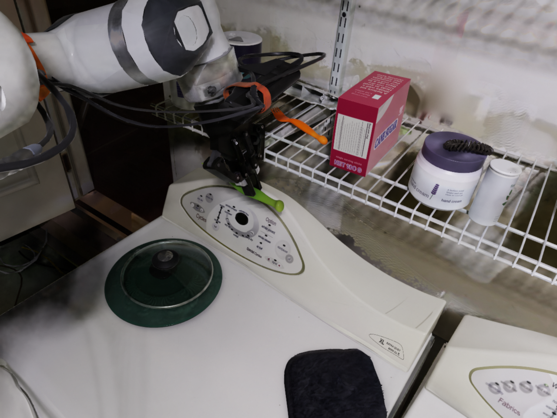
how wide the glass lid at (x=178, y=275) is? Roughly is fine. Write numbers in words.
nineteen centimetres
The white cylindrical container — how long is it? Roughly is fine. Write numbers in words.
ten centimetres
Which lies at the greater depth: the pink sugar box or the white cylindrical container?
the pink sugar box
